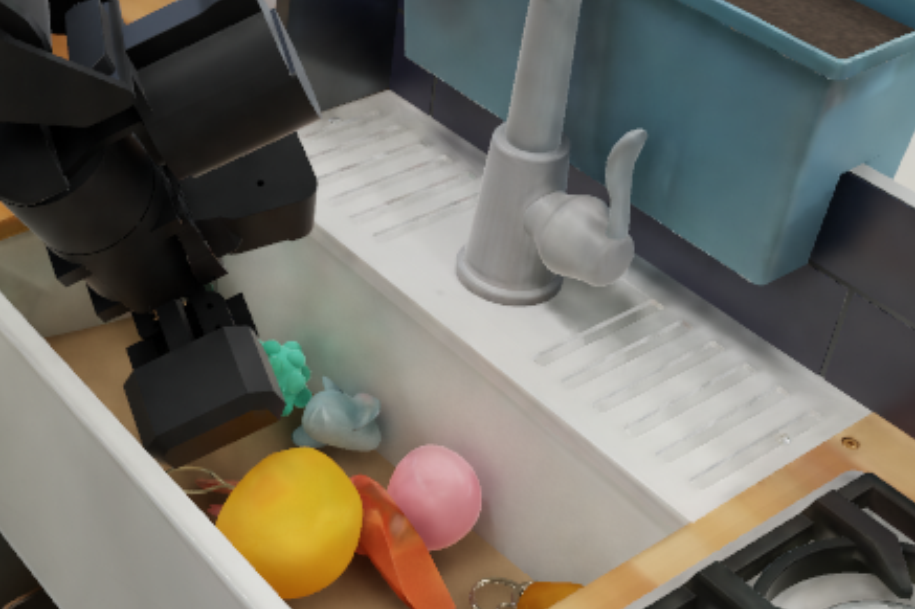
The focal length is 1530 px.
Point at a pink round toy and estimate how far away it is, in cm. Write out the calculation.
Position in the image: (436, 513)
Edges: (410, 452), (466, 532)
Size in pixels = √((466 - 410)² + (532 - 452)²) = 98 px
Physical size ≈ 4.4 cm
Depth = focal length · physical size / size in pixels = 1530 · 4.4 / 98 = 68.7 cm
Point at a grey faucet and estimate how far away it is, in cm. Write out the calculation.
Position in the image: (528, 241)
Edges: (477, 202), (634, 249)
Size in pixels = √((634 - 477)² + (249 - 202)²) = 164 px
Physical size ≈ 7.5 cm
Depth = focal length · physical size / size in pixels = 1530 · 7.5 / 164 = 70.0 cm
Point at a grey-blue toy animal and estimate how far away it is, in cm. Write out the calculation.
Position in the image: (331, 411)
Edges: (305, 409), (380, 439)
Size in pixels = √((380 - 305)² + (439 - 409)²) = 81 px
Physical size ≈ 4.0 cm
Depth = focal length · physical size / size in pixels = 1530 · 4.0 / 81 = 75.6 cm
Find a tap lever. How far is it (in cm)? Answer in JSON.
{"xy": [614, 172], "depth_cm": 63.0}
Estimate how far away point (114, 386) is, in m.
0.78
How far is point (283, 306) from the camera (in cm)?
80.1
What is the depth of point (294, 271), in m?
0.78
